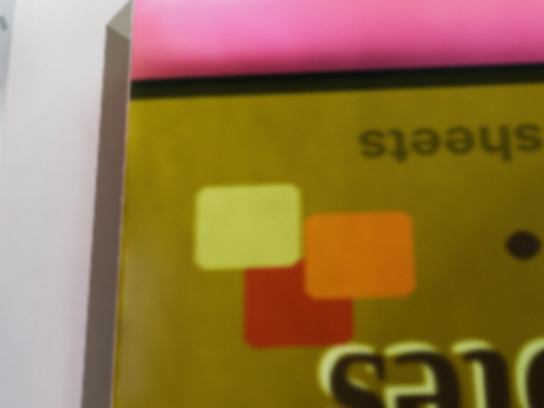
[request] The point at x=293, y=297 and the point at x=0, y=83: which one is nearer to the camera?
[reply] The point at x=293, y=297 is the nearer one.
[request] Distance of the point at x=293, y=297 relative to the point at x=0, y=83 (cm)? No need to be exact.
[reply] 7 centimeters or so.
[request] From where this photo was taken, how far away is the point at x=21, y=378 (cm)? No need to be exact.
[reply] About 24 centimeters from the camera.
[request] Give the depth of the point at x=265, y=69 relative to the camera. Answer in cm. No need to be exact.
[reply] Around 24 centimeters.
